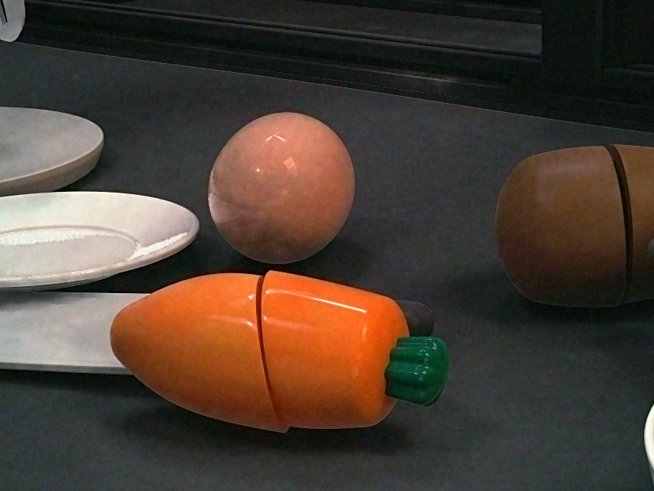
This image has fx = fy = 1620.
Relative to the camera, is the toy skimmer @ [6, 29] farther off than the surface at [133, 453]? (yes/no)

yes

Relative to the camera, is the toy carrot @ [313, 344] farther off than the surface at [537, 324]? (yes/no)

no

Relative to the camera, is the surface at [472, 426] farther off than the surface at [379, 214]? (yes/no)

no

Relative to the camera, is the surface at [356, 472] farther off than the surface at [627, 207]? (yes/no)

no

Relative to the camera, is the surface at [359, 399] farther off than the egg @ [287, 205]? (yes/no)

no

